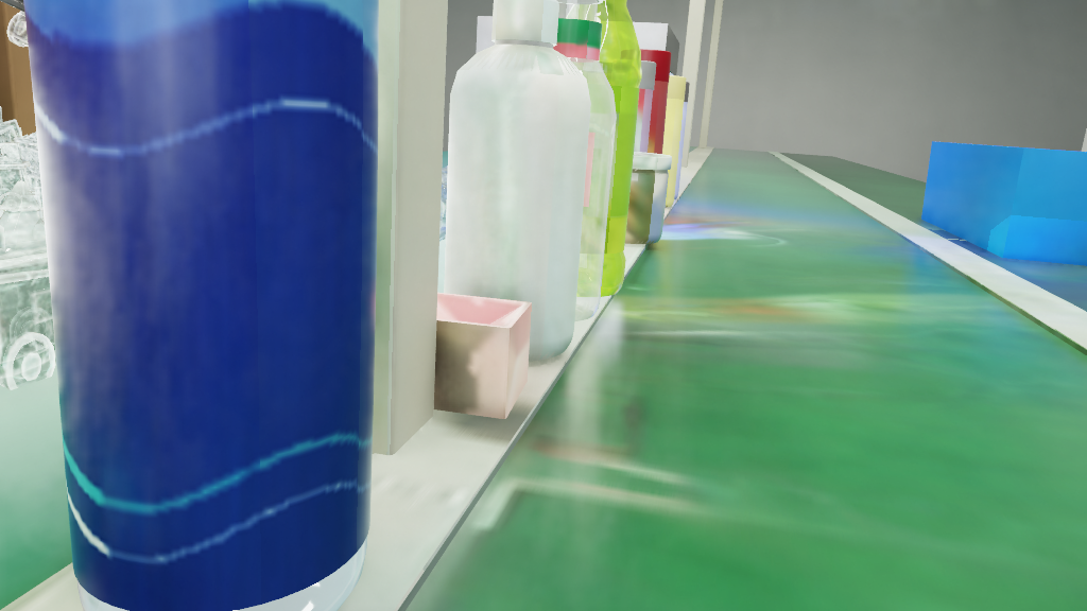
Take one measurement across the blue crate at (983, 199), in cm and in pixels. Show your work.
Physical size ≈ 12.5 cm
Edge pixels: (1002, 257), (1010, 146)
Size in pixels = √((1010 - 1002)² + (257 - 146)²) = 111 px
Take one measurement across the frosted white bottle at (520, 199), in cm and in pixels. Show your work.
Physical size ≈ 6.6 cm
Edge pixels: (446, 194), (583, 205)
Size in pixels = √((583 - 446)² + (205 - 194)²) = 137 px
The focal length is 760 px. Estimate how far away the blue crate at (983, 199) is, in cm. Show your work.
Distance = focal length · physical size / size in pixels = 760 · 12.5 / 111 = 85.6 cm
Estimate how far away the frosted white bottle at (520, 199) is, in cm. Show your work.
Distance = focal length · physical size / size in pixels = 760 · 6.6 / 137 = 36.6 cm
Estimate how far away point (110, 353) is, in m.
0.141
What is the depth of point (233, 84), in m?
0.131
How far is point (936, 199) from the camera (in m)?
1.132
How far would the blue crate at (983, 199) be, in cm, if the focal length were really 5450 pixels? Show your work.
Distance = focal length · physical size / size in pixels = 5450 · 12.5 / 111 = 613.7 cm
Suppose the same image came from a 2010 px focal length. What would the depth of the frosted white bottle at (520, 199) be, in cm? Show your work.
Distance = focal length · physical size / size in pixels = 2010 · 6.6 / 137 = 96.8 cm
